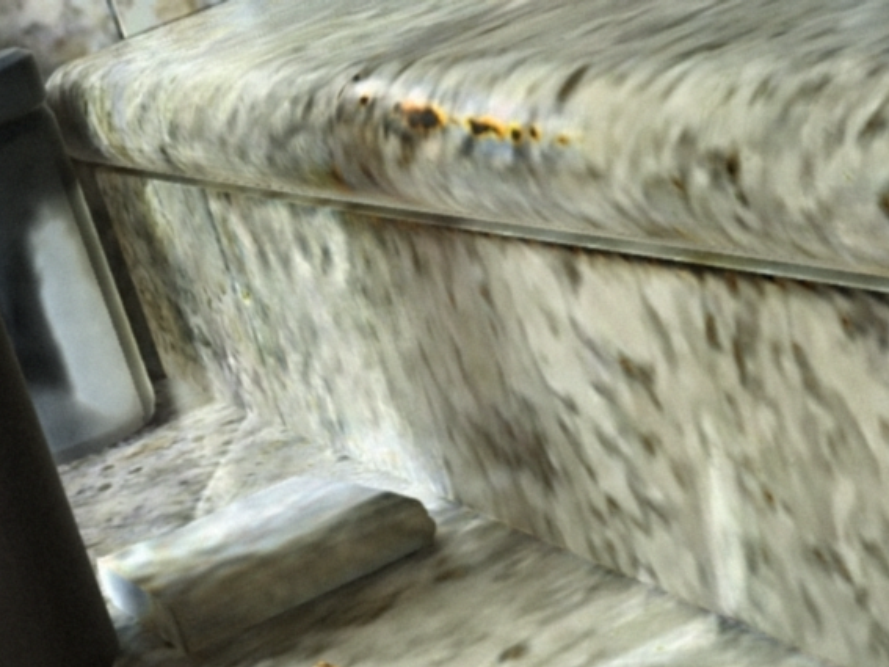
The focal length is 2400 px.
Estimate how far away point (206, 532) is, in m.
0.62
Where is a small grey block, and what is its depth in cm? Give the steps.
Location: (192, 572)
Edge pixels: (127, 613), (409, 497)
Span in the image = √((409 - 127)² + (613 - 497)²) = 305 px
True span ≈ 7.7 cm
Distance = focal length · true span / span in the image = 2400 · 7.7 / 305 = 60.6 cm
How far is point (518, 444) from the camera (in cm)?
55.2
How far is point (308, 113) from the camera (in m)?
0.57
